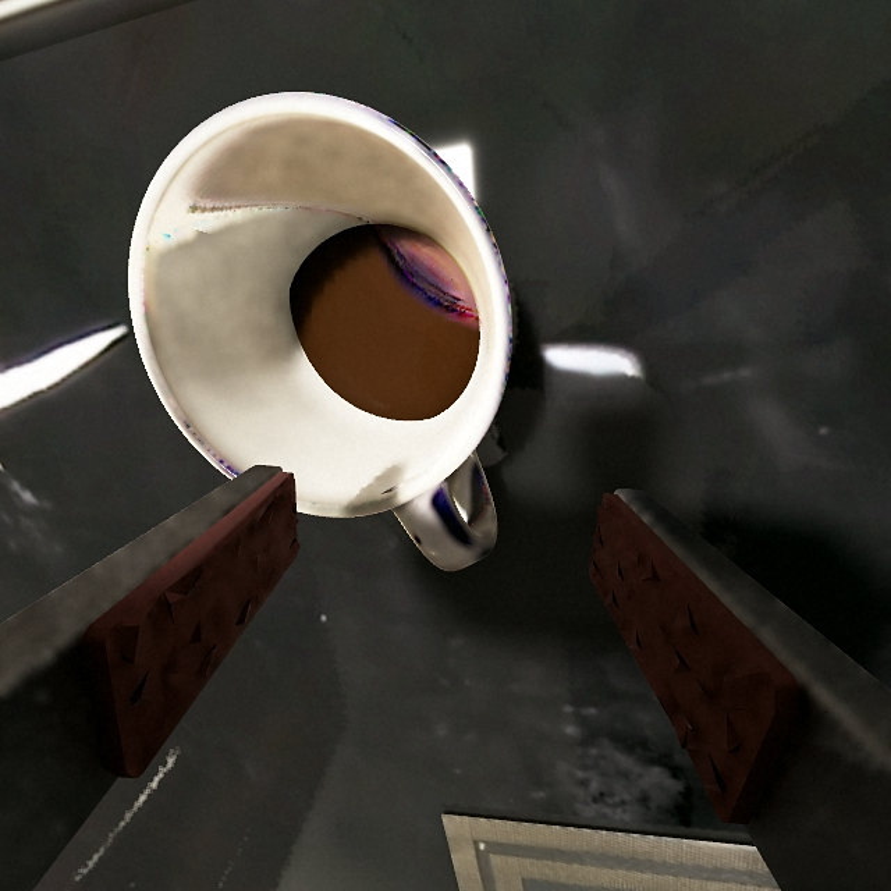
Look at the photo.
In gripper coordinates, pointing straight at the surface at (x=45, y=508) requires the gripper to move down.
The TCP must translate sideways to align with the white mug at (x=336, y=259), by 0.039 metres left.
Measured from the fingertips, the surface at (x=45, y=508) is 0.250 metres away.
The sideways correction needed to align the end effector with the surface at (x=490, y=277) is 0.008 metres right.
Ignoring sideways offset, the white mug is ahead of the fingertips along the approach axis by 0.079 metres.
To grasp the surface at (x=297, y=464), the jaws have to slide left.
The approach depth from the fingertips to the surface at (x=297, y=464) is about 0.042 metres.
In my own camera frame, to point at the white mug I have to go up.
